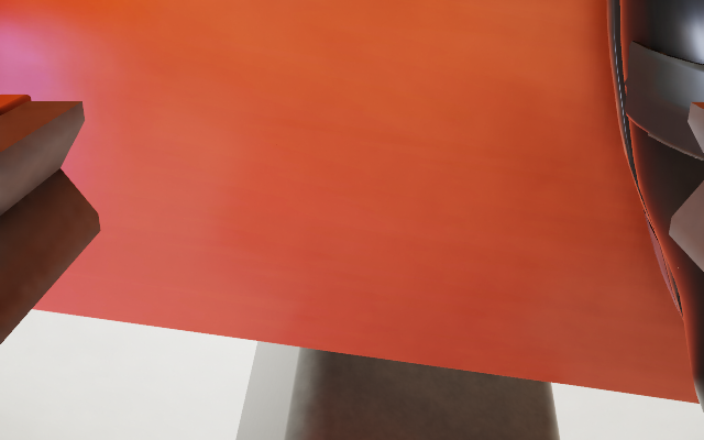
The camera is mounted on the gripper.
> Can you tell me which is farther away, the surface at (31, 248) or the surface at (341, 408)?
The surface at (341, 408).
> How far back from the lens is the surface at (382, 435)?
14.3 inches.
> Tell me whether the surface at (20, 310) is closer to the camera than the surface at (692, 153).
Yes.
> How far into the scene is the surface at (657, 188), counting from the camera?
8.2 inches.
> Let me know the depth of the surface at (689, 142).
7.5 inches.
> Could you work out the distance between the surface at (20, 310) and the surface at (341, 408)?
11.6 inches.
